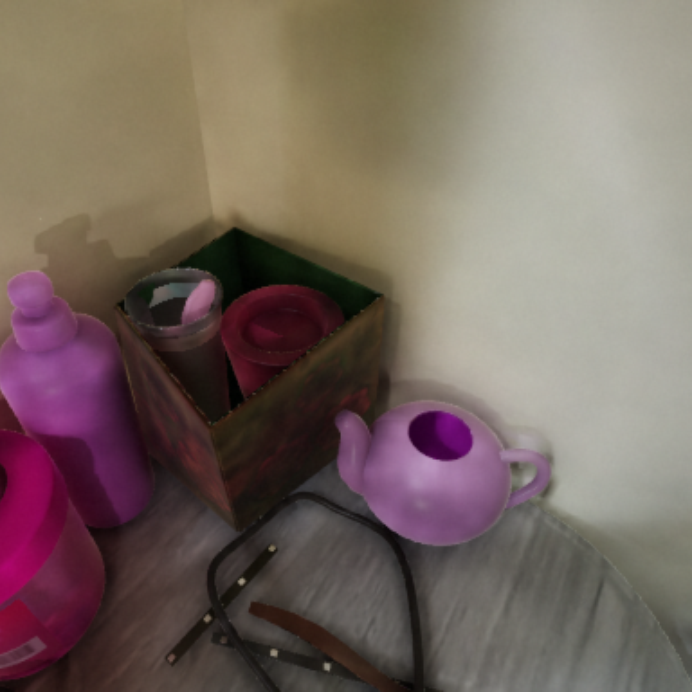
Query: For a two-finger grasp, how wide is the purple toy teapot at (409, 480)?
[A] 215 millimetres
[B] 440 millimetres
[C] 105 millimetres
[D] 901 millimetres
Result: [C]
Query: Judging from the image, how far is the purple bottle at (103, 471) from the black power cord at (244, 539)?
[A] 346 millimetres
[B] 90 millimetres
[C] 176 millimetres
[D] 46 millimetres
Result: [B]
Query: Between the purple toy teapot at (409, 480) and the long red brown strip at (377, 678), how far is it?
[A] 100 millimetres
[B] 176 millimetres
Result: [A]
